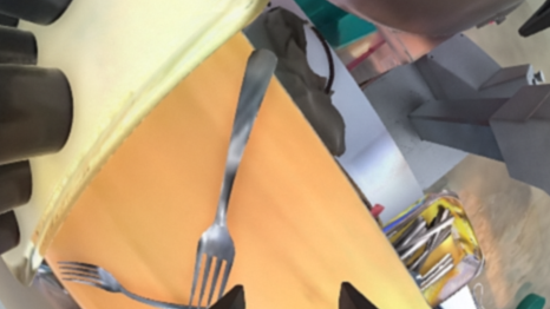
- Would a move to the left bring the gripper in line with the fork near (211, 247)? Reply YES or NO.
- YES
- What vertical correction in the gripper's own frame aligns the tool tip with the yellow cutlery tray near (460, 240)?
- Go 16.5 cm down.
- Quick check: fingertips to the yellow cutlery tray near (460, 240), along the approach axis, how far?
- Roughly 26.5 cm.
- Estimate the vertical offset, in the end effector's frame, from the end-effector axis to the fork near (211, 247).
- Move 1.5 cm down.
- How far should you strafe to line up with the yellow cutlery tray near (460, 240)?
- 30.3 cm to the right or so.
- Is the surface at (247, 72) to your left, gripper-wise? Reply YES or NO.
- YES
